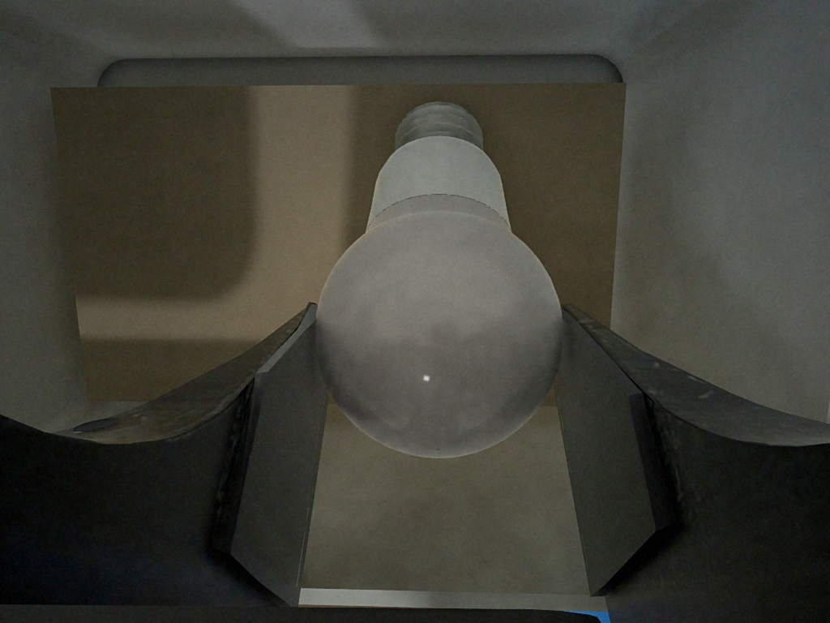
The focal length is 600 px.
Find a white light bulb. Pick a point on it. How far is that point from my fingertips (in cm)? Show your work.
Where the fingertips would meet: at (437, 300), depth ~ 14.4 cm
White light bulb: at (472, 331), depth ~ 11.2 cm
Ahead = object depth - fingertip depth = 11.2 - 14.4 = -3.2 cm
Right of the fingertips ~ 0.5 cm
Down from the fingertips ~ 0.6 cm
Distance = sqrt(ahead**2 + right**2 + down**2) = sqrt((-3.2)**2 + 0.5**2 + 0.6**2) = 3.3 cm
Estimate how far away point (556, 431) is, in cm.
23.1
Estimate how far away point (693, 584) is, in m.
0.08
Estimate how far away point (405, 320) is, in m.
0.11
